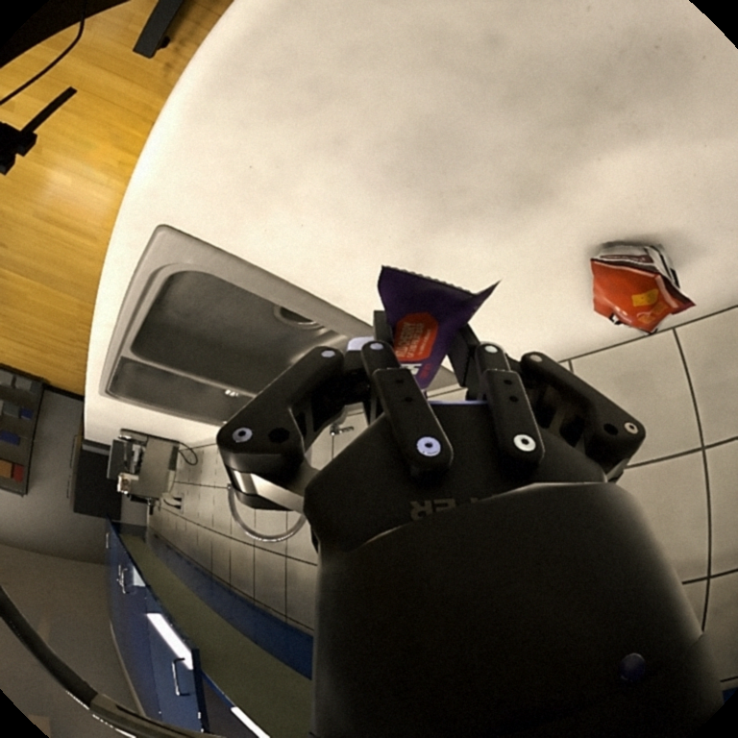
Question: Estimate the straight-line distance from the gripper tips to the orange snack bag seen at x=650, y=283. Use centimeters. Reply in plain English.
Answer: The distance from the fingertips to the orange snack bag is 24.7 cm.

